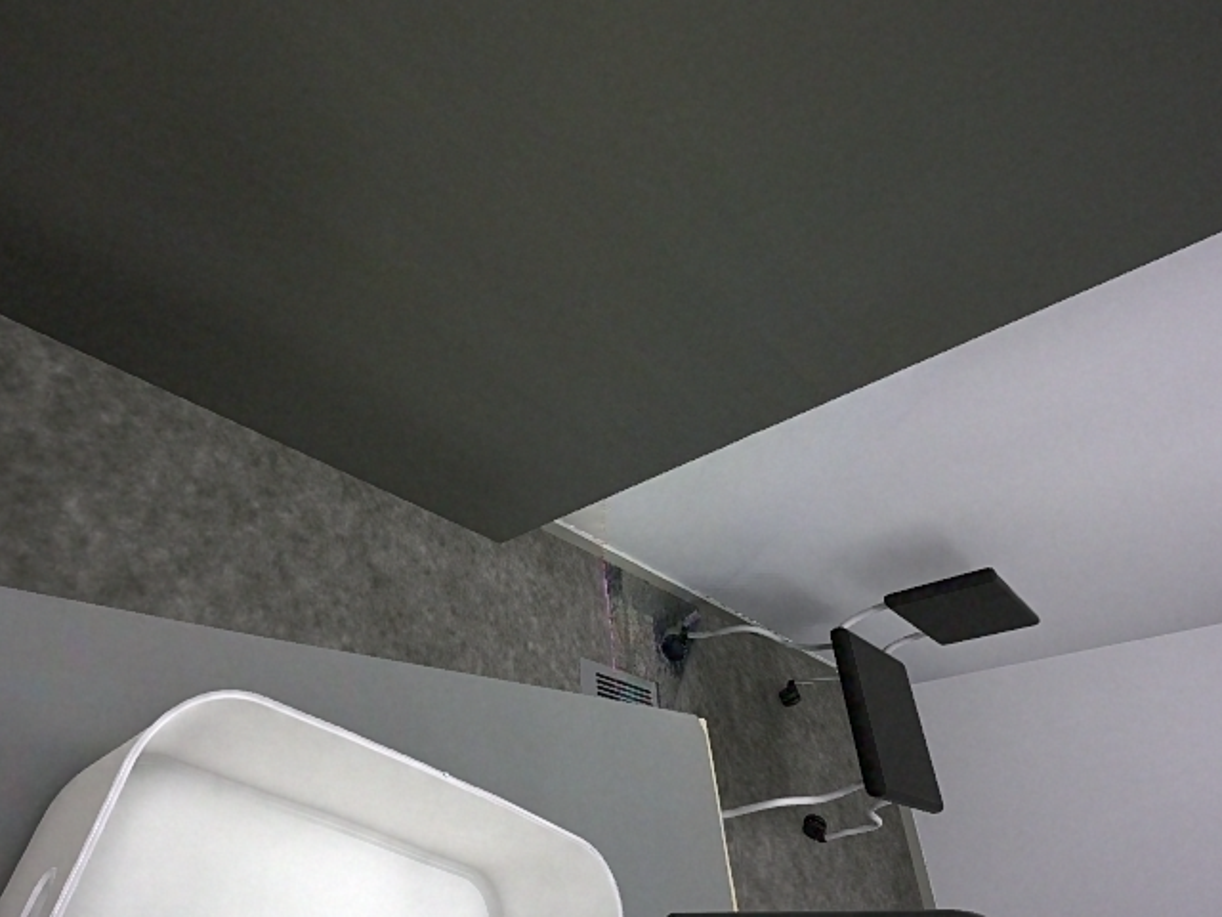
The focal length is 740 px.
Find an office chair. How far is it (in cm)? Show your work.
Pixel: (873, 730)
Edge pixels: (847, 619), (886, 803)
Span in the image = √((886 − 847)² + (803 − 619)²) = 188 px
Physical span ≈ 46.3 cm
Distance = focal length × physical span / span in the image = 740 × 46.3 / 188 = 182.2 cm
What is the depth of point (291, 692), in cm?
41.2
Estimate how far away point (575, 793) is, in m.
0.551
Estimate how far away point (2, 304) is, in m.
1.101
